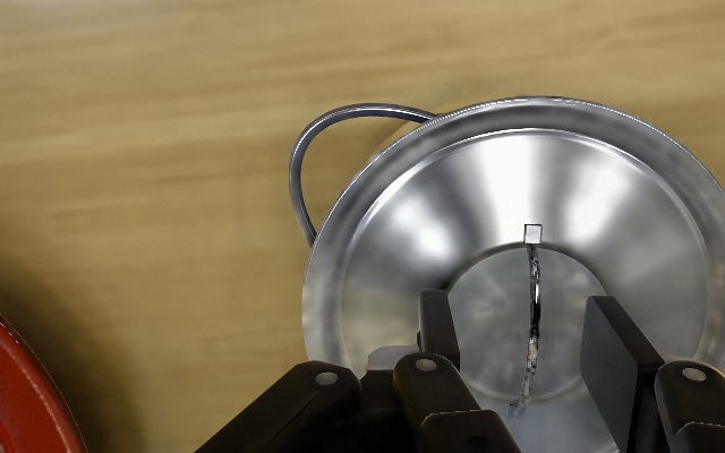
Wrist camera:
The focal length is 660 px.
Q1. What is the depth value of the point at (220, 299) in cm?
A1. 24.8 centimeters.

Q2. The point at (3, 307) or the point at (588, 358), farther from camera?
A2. The point at (3, 307).

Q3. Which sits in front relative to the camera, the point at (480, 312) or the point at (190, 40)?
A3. The point at (480, 312).

